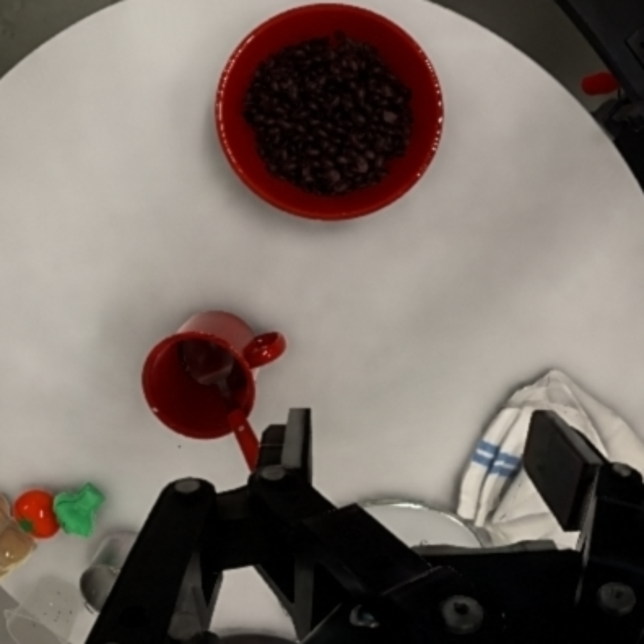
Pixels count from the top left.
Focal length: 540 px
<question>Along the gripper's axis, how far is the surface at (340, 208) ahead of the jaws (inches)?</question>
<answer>Approximately 9.9 inches.</answer>
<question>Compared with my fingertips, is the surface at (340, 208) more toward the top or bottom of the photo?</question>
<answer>The surface at (340, 208) is nearer the top of the photo than the fingertips.</answer>
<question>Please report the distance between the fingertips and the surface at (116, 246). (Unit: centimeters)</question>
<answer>Around 37.6 centimeters, I'd say.</answer>
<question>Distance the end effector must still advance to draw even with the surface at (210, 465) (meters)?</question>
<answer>About 0.315 meters along the axis.</answer>
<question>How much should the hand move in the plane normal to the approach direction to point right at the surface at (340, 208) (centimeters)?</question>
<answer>You'd move 1.4 centimeters left and 5.3 centimeters up.</answer>
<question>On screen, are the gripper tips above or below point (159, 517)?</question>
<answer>In the picture, the gripper tips are above point (159, 517).</answer>
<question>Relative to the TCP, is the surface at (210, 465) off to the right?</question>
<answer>Nope</answer>
